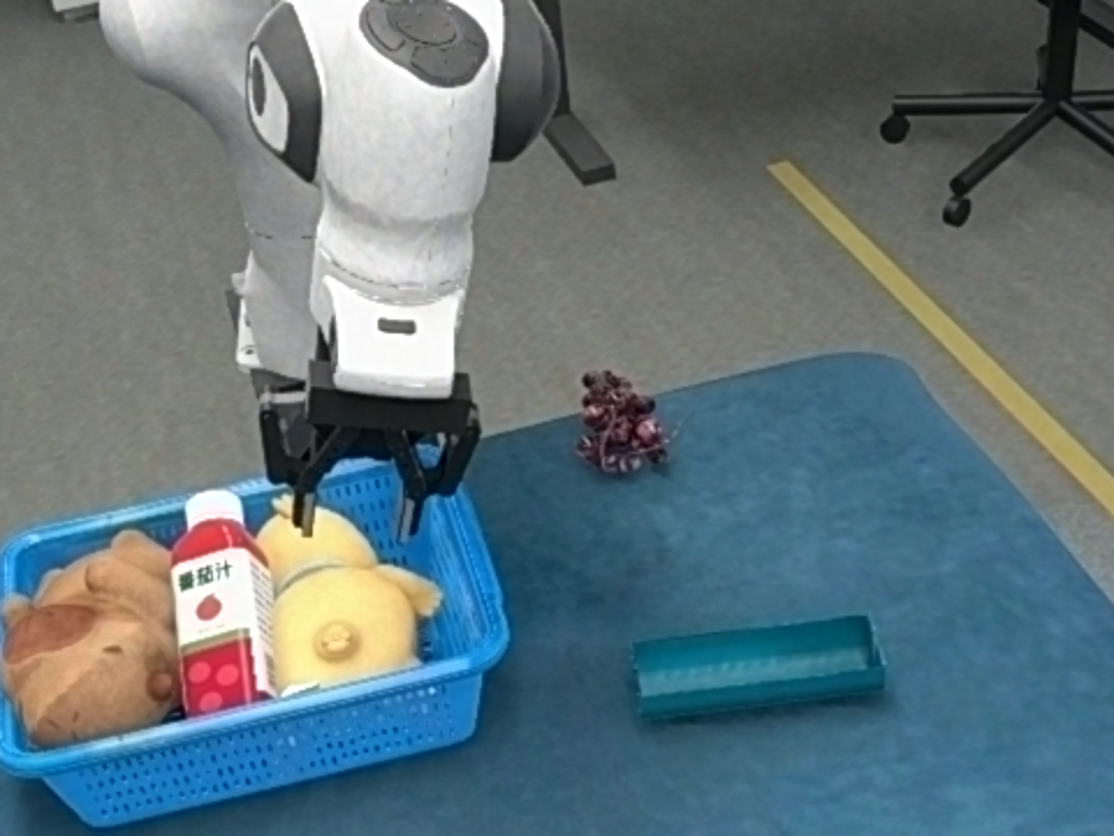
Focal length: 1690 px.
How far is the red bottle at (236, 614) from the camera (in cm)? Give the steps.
Real size ≈ 6.6 cm
Edge pixels: (176, 621), (273, 611)
Size in the image = √((273 − 176)² + (621 − 611)²) = 98 px
Distance = focal length × real size ÷ size in the image = 1690 × 6.6 ÷ 98 = 113.8 cm
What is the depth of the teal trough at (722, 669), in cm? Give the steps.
Real size ≈ 17.5 cm
Edge pixels: (634, 680), (881, 651)
Size in the image = √((881 − 634)² + (680 − 651)²) = 249 px
Distance = focal length × real size ÷ size in the image = 1690 × 17.5 ÷ 249 = 118.8 cm
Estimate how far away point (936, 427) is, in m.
1.417
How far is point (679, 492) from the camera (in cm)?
138.9
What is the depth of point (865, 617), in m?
1.195
